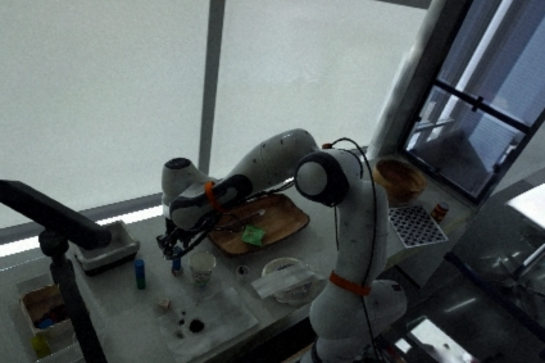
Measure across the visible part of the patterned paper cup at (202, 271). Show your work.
True size ≈ 12.8 cm
Edge pixels: (202, 251), (202, 288)
Apparent size = 288 - 251 = 37 px
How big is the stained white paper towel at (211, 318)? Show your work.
True size ≈ 27.2 cm
Edge pixels: (166, 343), (243, 301)
Apparent size = √((243 - 166)² + (343 - 301)²) = 88 px
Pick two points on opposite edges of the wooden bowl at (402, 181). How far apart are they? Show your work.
True size ≈ 30.0 cm
Edge pixels: (378, 161), (416, 198)
Apparent size = √((416 - 378)² + (198 - 161)²) = 53 px
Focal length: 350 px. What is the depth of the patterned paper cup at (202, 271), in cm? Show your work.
Depth = focal length × true size / apparent size = 350 × 12.8 / 37 = 121.1 cm
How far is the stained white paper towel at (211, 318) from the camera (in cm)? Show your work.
Depth = focal length × true size / apparent size = 350 × 27.2 / 88 = 108.2 cm
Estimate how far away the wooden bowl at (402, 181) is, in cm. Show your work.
Depth = focal length × true size / apparent size = 350 × 30.0 / 53 = 198.1 cm
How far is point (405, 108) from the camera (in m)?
2.121
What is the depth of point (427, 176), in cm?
222.6
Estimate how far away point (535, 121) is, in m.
1.702
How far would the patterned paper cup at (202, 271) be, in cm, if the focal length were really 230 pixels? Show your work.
Depth = focal length × true size / apparent size = 230 × 12.8 / 37 = 79.6 cm
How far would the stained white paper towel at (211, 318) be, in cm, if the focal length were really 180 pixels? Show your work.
Depth = focal length × true size / apparent size = 180 × 27.2 / 88 = 55.6 cm
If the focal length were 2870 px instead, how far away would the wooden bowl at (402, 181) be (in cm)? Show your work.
Depth = focal length × true size / apparent size = 2870 × 30.0 / 53 = 1624.5 cm
